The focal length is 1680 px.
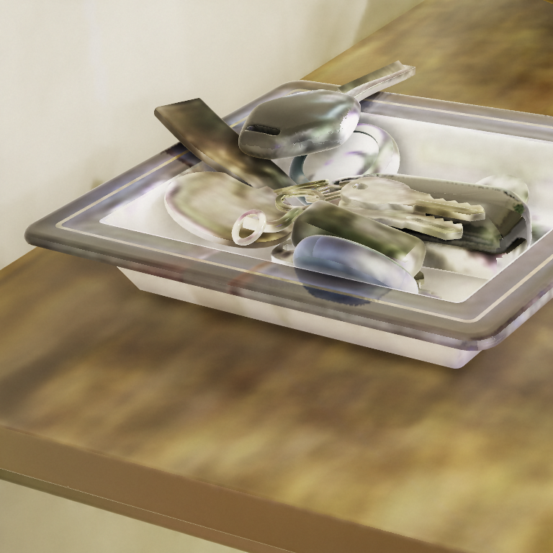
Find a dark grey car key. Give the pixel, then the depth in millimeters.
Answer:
[284, 121], 540 millimeters

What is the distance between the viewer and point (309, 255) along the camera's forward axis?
461mm

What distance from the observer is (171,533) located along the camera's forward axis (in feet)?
2.18

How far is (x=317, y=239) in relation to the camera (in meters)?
0.46

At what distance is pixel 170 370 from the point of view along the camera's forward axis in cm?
47.5

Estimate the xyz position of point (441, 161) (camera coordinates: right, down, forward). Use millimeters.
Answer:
(54, -38, 553)

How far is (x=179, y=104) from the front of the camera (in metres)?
0.57

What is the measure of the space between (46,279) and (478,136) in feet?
0.48

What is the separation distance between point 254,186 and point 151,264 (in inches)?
2.71

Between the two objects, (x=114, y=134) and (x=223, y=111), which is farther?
(x=223, y=111)

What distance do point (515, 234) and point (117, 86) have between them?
0.17 m

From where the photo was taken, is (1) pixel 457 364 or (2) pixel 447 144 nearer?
(1) pixel 457 364

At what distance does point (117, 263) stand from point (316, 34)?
9.45 inches

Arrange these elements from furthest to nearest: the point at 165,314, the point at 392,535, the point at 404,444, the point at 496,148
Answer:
1. the point at 496,148
2. the point at 165,314
3. the point at 404,444
4. the point at 392,535

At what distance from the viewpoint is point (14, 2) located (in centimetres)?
54.0

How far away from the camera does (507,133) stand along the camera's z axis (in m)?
0.54

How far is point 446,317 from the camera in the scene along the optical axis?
0.43m

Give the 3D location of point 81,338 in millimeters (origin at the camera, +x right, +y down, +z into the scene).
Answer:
(-58, 19, 498)
